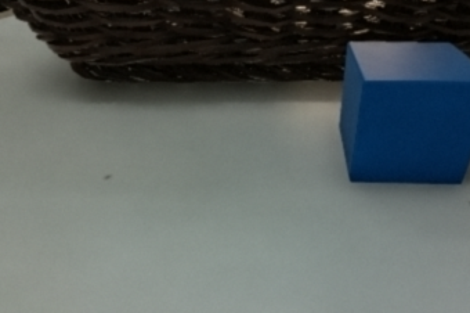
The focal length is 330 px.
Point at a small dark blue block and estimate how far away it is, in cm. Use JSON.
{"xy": [423, 135], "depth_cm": 7.7}
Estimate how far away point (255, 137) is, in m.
0.10
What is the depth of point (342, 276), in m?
0.06
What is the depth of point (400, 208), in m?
0.08
